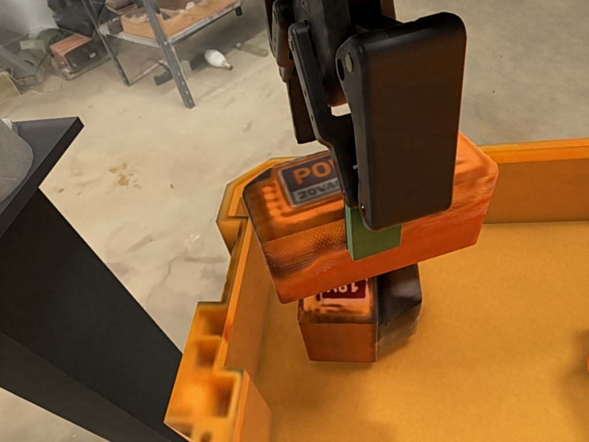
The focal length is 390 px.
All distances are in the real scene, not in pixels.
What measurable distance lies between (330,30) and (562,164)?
0.829 ft

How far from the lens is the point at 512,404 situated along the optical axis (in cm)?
24.1

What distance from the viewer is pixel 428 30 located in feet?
0.297

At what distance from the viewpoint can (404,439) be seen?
237 mm

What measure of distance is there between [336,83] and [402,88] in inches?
1.66

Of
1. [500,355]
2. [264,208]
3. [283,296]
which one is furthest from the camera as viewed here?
[500,355]

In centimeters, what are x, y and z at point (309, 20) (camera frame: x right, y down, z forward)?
(0.5, -6.8, 13.2)

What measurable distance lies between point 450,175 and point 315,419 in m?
0.200

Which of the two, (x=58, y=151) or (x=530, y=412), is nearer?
(x=530, y=412)

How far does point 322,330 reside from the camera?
231 mm

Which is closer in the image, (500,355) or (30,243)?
(500,355)

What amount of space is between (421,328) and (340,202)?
0.496ft

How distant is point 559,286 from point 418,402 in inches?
5.53

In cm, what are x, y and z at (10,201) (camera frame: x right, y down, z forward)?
(-23.4, -1.6, 31.8)

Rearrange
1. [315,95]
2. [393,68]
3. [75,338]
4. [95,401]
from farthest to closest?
1. [95,401]
2. [75,338]
3. [315,95]
4. [393,68]

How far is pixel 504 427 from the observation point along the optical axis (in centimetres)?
23.3

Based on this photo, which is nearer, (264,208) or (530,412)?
(264,208)

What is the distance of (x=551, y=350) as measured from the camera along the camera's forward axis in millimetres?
259

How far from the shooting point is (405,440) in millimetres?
236

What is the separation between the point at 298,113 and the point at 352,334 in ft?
0.442

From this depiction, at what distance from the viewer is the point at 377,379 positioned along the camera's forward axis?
0.263m

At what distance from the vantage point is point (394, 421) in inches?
9.61

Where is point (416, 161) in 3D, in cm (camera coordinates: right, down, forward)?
(3.4, -1.7, 10.9)
